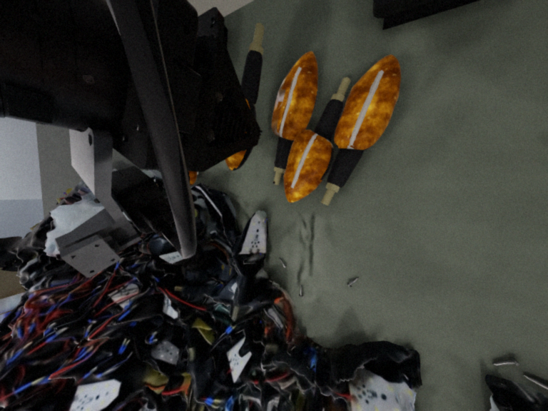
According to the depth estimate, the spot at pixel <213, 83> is 3in from the camera.
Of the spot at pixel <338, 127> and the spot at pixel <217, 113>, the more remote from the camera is the spot at pixel <338, 127>.
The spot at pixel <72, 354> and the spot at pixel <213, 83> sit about 14in from each other.
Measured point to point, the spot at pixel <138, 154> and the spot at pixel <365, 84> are 6in apart.
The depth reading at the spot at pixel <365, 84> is 5in.
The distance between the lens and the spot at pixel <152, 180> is 4in.
